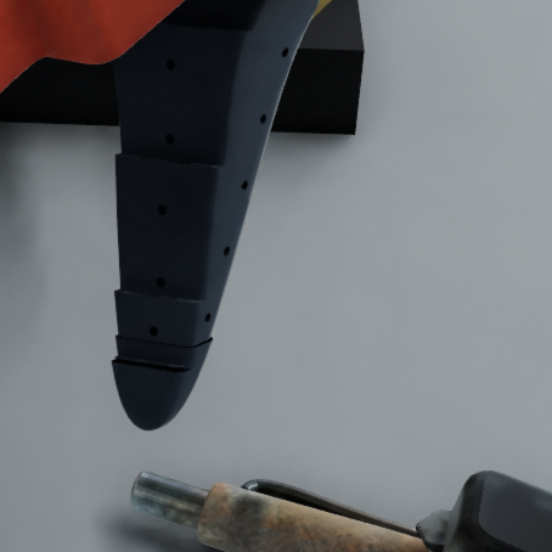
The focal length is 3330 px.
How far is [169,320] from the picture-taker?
0.480 metres

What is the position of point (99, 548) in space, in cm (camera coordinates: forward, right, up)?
(52.0, -2.8, -4.3)

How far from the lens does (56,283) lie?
57.4cm

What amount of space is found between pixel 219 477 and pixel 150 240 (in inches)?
2.65

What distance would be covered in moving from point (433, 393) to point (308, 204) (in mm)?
56

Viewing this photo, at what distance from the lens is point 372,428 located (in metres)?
0.549

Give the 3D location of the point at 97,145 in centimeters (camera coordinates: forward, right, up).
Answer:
(60.9, -3.2, 2.4)

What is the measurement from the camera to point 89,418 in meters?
0.545

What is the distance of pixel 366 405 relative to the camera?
554 mm

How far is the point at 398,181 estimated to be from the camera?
60.7 cm

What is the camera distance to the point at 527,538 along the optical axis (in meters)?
0.487

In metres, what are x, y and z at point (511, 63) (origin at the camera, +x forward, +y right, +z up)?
(0.642, 0.045, 0.041)

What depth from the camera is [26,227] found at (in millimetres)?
587

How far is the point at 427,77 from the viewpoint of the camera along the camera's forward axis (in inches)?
25.02
